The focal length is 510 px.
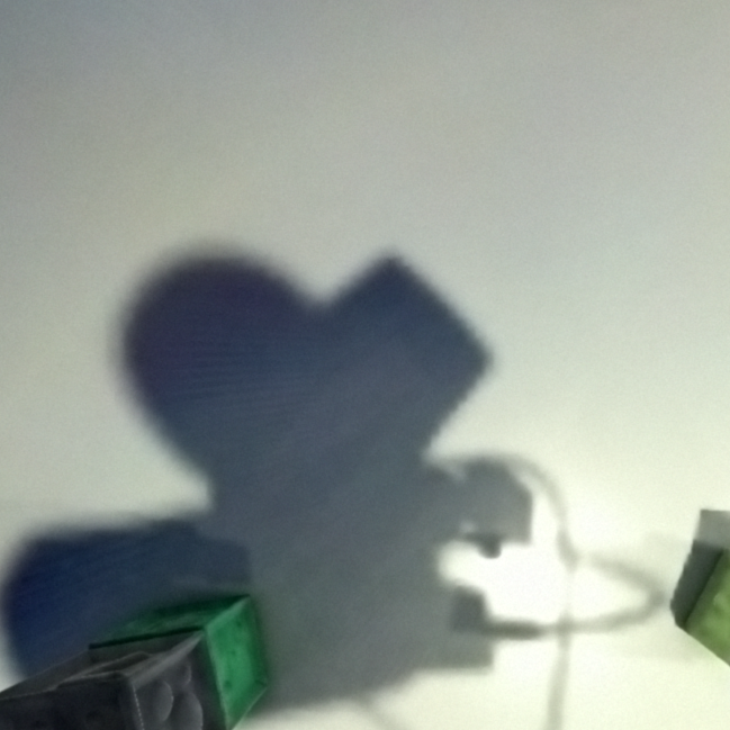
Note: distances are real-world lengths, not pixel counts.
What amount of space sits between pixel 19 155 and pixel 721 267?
1.219ft

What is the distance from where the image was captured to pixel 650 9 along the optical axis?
29.7 cm

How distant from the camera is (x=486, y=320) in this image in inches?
11.15

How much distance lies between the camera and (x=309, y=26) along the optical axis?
0.33 metres

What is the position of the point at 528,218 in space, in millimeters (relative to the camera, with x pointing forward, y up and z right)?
(289, 72, 93)

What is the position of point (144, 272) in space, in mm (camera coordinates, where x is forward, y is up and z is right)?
(323, 37, -105)

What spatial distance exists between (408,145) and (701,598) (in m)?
0.29

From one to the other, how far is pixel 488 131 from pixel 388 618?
0.27 m

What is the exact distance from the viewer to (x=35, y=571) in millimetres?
306

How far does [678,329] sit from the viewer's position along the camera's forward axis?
0.858 ft

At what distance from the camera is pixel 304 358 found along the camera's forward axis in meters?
0.30

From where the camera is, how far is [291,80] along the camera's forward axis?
1.069 feet

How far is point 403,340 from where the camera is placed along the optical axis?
0.951 ft

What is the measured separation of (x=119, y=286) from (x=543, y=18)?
0.26 metres

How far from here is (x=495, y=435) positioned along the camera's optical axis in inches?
10.64

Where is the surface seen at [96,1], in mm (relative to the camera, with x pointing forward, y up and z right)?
(352, 166, -120)
